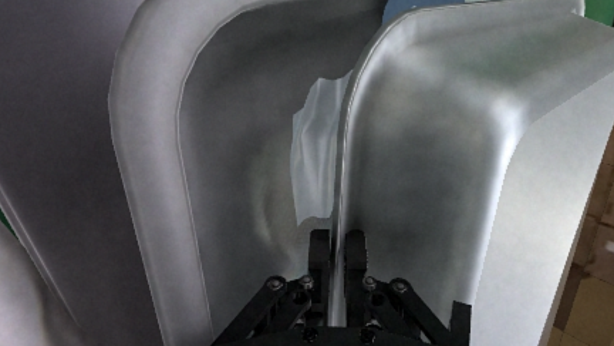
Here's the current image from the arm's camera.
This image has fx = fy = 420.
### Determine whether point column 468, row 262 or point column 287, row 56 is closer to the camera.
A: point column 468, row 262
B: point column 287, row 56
A

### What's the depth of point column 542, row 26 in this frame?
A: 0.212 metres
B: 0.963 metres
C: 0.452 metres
A

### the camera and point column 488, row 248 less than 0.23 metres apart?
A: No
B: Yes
B

